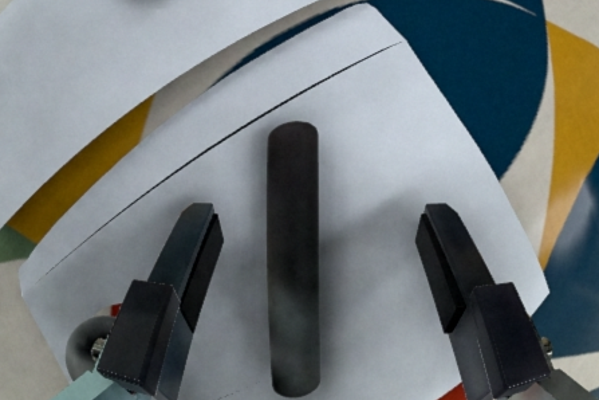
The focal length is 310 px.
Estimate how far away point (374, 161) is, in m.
0.11
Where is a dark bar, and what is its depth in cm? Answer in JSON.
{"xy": [287, 240], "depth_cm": 8.5}
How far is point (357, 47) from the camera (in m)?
0.11
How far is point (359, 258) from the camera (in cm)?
10.1
